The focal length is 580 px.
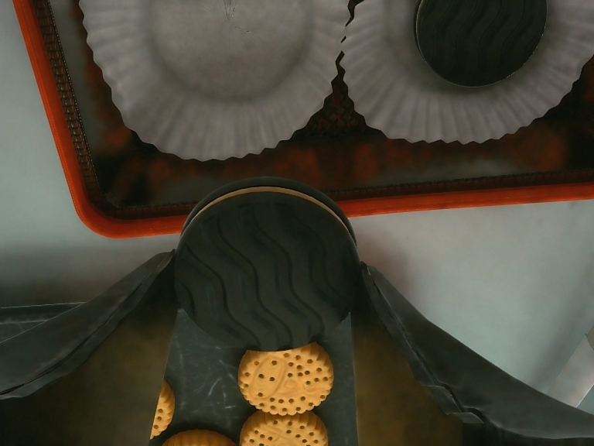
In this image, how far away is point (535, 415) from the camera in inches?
2.59

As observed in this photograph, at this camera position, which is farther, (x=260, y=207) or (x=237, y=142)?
(x=237, y=142)

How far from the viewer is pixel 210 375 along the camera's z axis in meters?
0.304

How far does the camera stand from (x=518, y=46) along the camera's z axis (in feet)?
0.688

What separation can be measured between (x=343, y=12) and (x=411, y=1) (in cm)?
3.1

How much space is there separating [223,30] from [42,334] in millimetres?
157

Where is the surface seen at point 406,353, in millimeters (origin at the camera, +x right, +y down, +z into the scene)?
(18, 21, 92)

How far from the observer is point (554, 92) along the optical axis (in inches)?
8.43

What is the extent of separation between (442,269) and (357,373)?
155 millimetres

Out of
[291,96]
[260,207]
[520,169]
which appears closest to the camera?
[260,207]

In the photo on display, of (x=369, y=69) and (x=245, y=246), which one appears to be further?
(x=369, y=69)

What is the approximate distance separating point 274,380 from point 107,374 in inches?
8.16

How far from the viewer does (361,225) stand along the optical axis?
26.4 centimetres

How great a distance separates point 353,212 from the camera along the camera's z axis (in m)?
0.191

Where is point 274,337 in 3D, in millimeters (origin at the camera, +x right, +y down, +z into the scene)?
(-6, 29, 149)

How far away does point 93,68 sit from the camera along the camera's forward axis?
20.0cm

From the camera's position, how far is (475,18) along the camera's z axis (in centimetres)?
20.5
